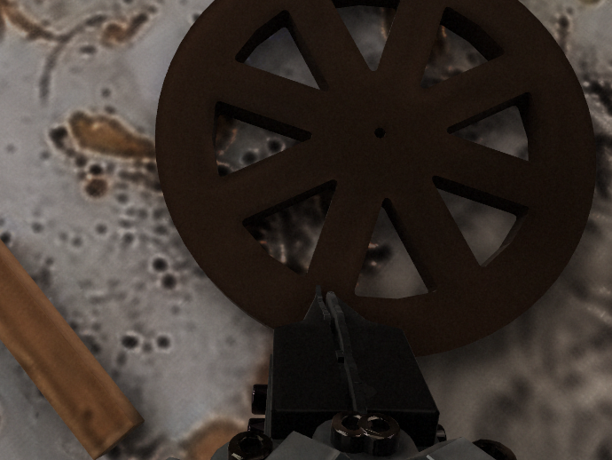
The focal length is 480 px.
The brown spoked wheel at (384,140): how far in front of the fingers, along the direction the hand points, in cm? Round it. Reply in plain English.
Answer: About 2 centimeters, forward only.
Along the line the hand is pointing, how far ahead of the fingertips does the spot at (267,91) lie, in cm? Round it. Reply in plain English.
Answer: The spot at (267,91) is 3 centimeters ahead.
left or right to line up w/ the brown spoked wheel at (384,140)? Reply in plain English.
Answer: That's right.
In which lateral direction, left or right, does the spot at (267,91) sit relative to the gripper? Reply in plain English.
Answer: I'm going with left.
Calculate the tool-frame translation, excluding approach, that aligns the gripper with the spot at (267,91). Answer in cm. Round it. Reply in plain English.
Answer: You'd move 2 centimeters left and 5 centimeters up.
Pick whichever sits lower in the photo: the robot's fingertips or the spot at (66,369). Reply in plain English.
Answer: In the photo, the spot at (66,369) appears lower than the robot's fingertips.
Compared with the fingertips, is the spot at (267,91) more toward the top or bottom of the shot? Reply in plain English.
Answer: The spot at (267,91) is closer to the top edge than the fingertips.
